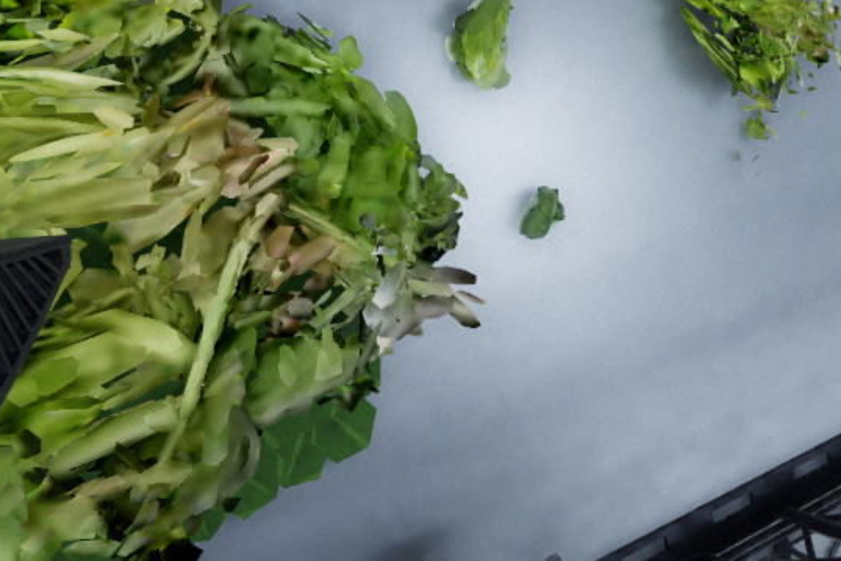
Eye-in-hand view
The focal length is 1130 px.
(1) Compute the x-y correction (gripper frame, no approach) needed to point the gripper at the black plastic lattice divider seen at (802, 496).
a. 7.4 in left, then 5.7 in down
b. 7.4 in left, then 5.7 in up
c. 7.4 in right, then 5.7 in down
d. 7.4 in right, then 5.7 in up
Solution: c
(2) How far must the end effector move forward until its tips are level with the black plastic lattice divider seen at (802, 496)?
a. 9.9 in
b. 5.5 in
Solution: a
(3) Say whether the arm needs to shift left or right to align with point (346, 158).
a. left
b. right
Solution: b
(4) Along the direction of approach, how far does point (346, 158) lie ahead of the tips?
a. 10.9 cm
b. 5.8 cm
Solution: a
